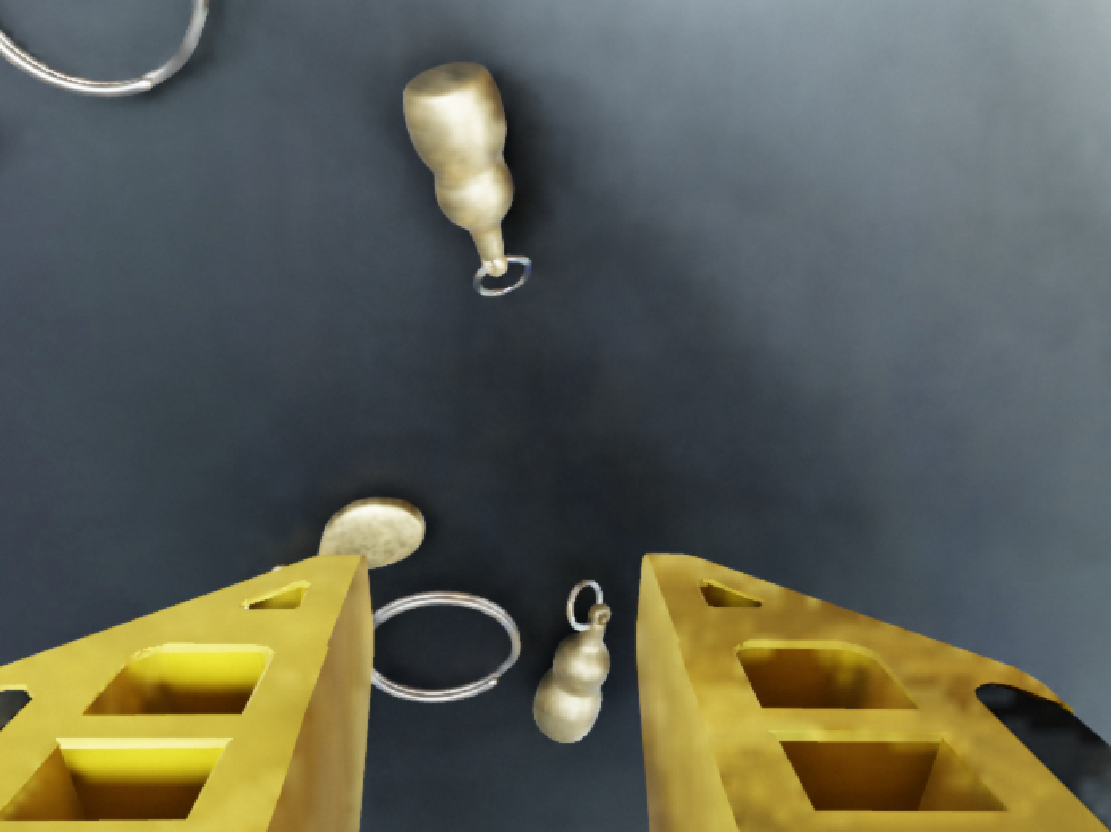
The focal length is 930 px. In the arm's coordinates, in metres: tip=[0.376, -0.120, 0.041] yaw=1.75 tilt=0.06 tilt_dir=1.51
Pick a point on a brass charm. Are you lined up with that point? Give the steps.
Brass charm: at (396, 533)
Going straight down, the gripper lands at: (489, 360)
Gap right in the image ~ -0.015 m
Gap up in the image ~ -0.028 m
Image right, in the arm's axes = (cos(yaw), sin(yaw)) = (cos(1.75), sin(1.75)) = (-0.178, 0.984)
Image up, in the arm's axes = (-sin(yaw), cos(yaw)) = (-0.984, -0.178)
Move = gap right * image right + gap up * image up = -0.015 * (-0.178, 0.984) + (-0.028) * (-0.984, -0.178) = (0.030, -0.010) m
New position = tip + move = (0.376, -0.120) + (0.030, -0.010) = (0.406, -0.130) m
Distance to move = sqrt(0.030**2 + (-0.010)**2) = 0.032 m
Lined up (within 0.02 m)? 0.032 >= 0.02, so no
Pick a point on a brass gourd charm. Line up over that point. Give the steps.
Brass gourd charm: at (467, 163)
Going straight down, the gripper lands at: (489, 360)
Gap right in the image ~ -0.003 m
Gap up in the image ~ 0.034 m
Image right, in the arm's axes = (cos(yaw), sin(yaw)) = (cos(1.75), sin(1.75)) = (-0.178, 0.984)
Image up, in the arm's axes = (-sin(yaw), cos(yaw)) = (-0.984, -0.178)
Move = gap right * image right + gap up * image up = -0.003 * (-0.178, 0.984) + 0.034 * (-0.984, -0.178) = (-0.033, -0.009) m
New position = tip + move = (0.376, -0.120) + (-0.033, -0.009) = (0.343, -0.129) m
Distance to move = sqrt((-0.033)**2 + (-0.009)**2) = 0.034 m
Already lined up (within 0.02 m)? 0.034 >= 0.02, so no
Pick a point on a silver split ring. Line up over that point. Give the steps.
Silver split ring: at (380, 682)
Going straight down, the gripper lands at: (489, 360)
Gap right in the image ~ -0.020 m
Gap up in the image ~ -0.064 m
Image right, in the arm's axes = (cos(yaw), sin(yaw)) = (cos(1.75), sin(1.75)) = (-0.178, 0.984)
Image up, in the arm's axes = (-sin(yaw), cos(yaw)) = (-0.984, -0.178)
Move = gap right * image right + gap up * image up = -0.020 * (-0.178, 0.984) + (-0.064) * (-0.984, -0.178) = (0.067, -0.008) m
New position = tip + move = (0.376, -0.120) + (0.067, -0.008) = (0.443, -0.128) m
Distance to move = sqrt(0.067**2 + (-0.008)**2) = 0.067 m
Already lined up (within 0.02 m)? 0.067 >= 0.02, so no
